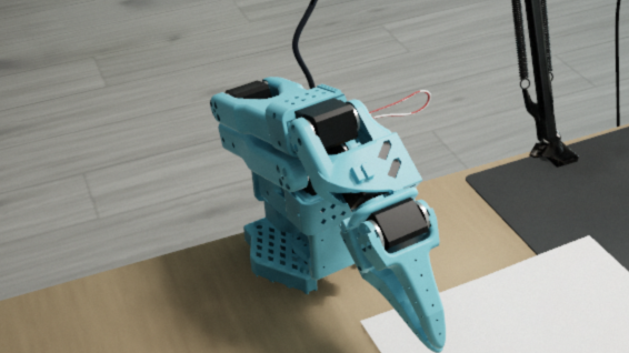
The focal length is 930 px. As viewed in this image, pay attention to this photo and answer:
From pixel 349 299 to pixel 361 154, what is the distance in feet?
0.508

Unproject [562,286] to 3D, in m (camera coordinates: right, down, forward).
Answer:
(0.191, 0.085, 0.717)

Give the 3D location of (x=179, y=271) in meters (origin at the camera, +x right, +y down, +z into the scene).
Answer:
(-0.110, 0.077, 0.758)

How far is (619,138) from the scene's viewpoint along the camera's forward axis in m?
0.879

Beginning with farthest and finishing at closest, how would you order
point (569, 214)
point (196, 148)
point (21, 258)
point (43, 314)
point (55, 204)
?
point (196, 148) → point (55, 204) → point (21, 258) → point (569, 214) → point (43, 314)

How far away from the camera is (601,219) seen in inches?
30.82

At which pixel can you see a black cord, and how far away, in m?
(309, 8), 0.788 m

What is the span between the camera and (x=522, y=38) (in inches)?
32.65

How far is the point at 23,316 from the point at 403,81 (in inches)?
71.81

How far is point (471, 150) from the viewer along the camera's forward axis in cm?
217.9

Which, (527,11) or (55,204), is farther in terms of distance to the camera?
(55,204)

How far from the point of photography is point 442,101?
2362mm

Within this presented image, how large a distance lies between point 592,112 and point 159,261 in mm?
1733

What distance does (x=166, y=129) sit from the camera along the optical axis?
7.605ft

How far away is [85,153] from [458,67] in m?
1.000

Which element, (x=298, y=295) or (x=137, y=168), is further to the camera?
(x=137, y=168)

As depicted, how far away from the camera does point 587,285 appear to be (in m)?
0.716

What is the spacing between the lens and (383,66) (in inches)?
99.40
